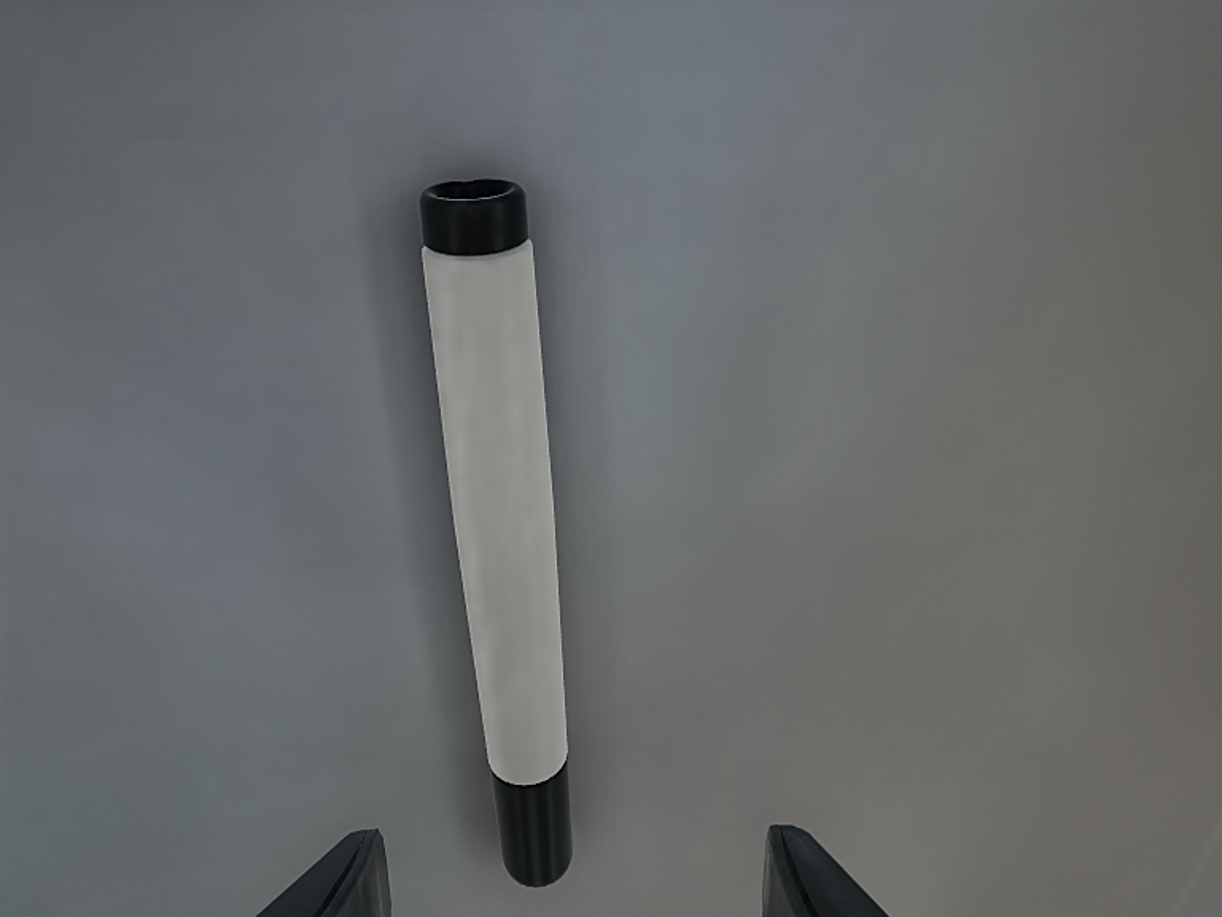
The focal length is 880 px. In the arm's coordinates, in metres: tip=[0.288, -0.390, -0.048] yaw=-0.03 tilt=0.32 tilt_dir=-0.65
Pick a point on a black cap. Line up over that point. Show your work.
Black cap: at (546, 820)
Going straight down, the gripper lands at: (531, 738)
Offset right in the image ≈ 0.001 m
Offset up in the image ≈ -0.016 m
Image right, in the arm's axes = (cos(yaw), sin(yaw)) = (cos(-0.03), sin(-0.03)) = (1.000, -0.030)
Image up, in the arm's axes = (-sin(yaw), cos(yaw)) = (0.030, 1.000)
Move = offset right · image right + offset up · image up = 0.001 · (1.000, -0.030) + (-0.016) · (0.030, 1.000) = (0.001, -0.016) m
Goal = tip + move = (0.288, -0.390) + (0.001, -0.016) = (0.289, -0.406) m
Distance to move = √(0.001² + (-0.016)²) = 0.016 m
Lined up before moving (within 0.02 m)? 0.016 < 0.02, so yes
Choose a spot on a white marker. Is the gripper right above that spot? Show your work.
White marker: at (462, 263)
Going straight down, the gripper lands at: (531, 738)
Offset right in the image ≈ -0.004 m
Offset up in the image ≈ 0.062 m
Image right, in the arm's axes = (cos(yaw), sin(yaw)) = (cos(-0.03), sin(-0.03)) = (1.000, -0.030)
Image up, in the arm's axes = (-sin(yaw), cos(yaw)) = (0.030, 1.000)
Move = offset right · image right + offset up · image up = -0.004 · (1.000, -0.030) + 0.062 · (0.030, 1.000) = (-0.002, 0.062) m
Goal = tip + move = (0.288, -0.390) + (-0.002, 0.062) = (0.286, -0.328) m
Distance to move = √((-0.002)² + 0.062²) = 0.062 m
Lined up (within 0.02 m)? 0.062 ≥ 0.02, so no
